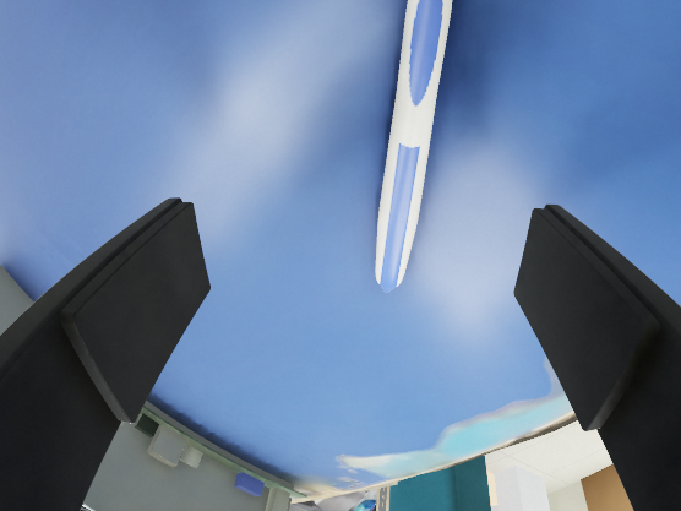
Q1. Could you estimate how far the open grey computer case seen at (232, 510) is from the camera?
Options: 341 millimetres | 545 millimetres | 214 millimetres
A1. 214 millimetres

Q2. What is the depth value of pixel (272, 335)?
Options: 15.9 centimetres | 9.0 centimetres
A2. 15.9 centimetres

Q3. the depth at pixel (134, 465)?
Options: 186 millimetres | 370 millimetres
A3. 186 millimetres

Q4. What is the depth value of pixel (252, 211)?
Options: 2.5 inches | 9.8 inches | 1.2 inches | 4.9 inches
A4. 4.9 inches

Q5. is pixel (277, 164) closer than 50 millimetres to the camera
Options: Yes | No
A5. No

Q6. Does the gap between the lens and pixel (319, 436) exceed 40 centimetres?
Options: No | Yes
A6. No

